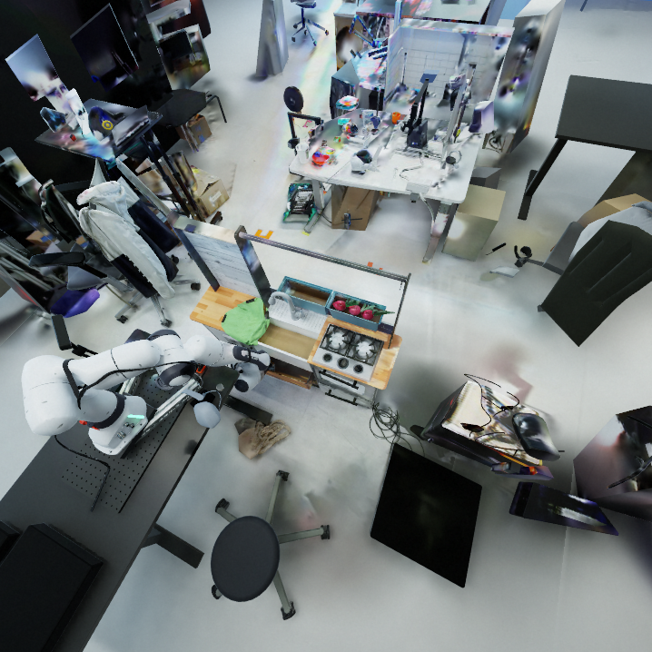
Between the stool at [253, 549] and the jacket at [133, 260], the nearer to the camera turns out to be the stool.
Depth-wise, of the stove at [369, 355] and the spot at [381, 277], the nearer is the stove at [369, 355].
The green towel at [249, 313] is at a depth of 1.55m.
